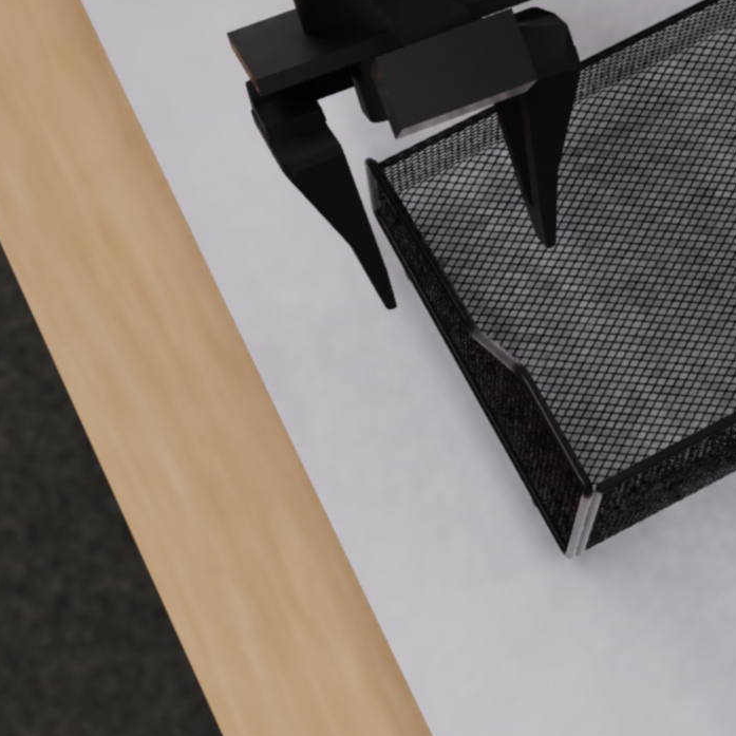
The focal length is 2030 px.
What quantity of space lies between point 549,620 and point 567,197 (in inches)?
7.21

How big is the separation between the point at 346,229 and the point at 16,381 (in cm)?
90.4

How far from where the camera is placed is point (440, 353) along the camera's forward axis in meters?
0.865

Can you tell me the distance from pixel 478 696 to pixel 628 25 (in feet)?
0.989

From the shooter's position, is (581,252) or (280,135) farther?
(581,252)

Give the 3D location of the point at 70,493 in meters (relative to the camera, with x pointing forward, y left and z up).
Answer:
(1.519, 0.222, -0.094)

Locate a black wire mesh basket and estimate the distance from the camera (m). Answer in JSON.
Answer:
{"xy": [485, 371], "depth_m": 0.800}

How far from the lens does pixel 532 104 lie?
0.668m

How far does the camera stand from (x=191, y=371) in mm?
887

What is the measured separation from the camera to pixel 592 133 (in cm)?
87.2

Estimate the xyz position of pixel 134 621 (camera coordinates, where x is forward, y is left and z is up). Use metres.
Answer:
(1.494, 0.172, -0.186)

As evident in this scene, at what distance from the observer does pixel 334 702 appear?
0.851 meters

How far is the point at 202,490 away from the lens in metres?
0.874

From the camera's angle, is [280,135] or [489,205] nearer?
[280,135]

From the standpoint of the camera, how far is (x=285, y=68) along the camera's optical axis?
2.114 ft

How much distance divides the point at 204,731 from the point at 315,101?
875mm

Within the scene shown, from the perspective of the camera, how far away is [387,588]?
841 mm
